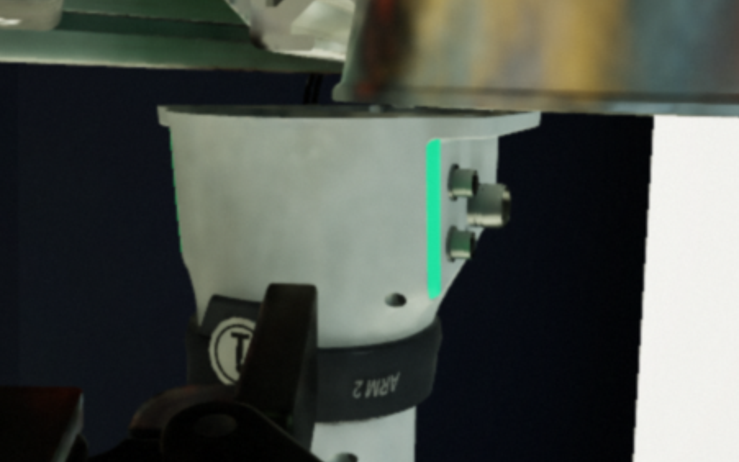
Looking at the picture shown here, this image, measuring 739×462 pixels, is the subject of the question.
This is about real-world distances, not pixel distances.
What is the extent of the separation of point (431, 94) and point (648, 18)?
0.026 m

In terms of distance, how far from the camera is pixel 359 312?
480 millimetres

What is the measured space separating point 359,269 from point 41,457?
1.229 ft

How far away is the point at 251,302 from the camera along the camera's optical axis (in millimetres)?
479

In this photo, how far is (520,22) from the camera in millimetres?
121

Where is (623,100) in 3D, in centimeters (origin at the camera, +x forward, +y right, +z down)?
(11.8, 2.8, -1.4)

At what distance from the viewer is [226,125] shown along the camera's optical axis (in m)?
0.461

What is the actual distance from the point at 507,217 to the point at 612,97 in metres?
0.439

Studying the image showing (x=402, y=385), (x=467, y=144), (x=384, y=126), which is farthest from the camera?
(x=467, y=144)

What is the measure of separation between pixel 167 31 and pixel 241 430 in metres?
0.453

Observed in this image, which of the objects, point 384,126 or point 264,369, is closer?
point 264,369

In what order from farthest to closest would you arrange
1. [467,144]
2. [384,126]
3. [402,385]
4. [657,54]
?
[467,144] > [402,385] > [384,126] > [657,54]

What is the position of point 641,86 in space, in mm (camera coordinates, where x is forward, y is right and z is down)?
(119, 30, -16)

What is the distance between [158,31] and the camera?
53.5 centimetres

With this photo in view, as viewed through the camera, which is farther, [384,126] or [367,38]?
[384,126]

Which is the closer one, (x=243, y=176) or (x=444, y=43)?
(x=444, y=43)

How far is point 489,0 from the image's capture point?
123 millimetres

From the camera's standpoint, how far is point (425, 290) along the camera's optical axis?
485 millimetres

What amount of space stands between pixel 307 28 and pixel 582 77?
15.0cm

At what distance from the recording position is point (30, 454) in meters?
0.102

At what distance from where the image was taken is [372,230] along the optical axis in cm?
47.1

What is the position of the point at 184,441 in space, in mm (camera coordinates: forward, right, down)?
(111, -19, 22)

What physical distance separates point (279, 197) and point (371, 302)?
0.064m
